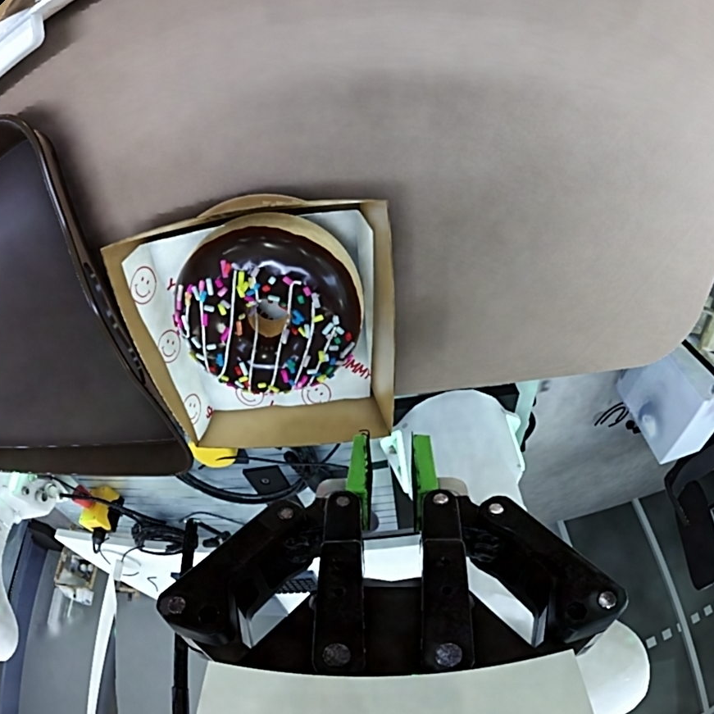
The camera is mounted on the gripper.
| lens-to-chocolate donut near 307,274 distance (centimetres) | 14.8 |
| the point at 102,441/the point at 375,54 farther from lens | point at 102,441 |
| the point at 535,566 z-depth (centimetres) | 8.7 |
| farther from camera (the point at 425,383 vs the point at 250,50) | point at 425,383 |
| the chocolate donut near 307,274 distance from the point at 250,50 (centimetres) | 10.6 |
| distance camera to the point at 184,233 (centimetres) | 16.7 |
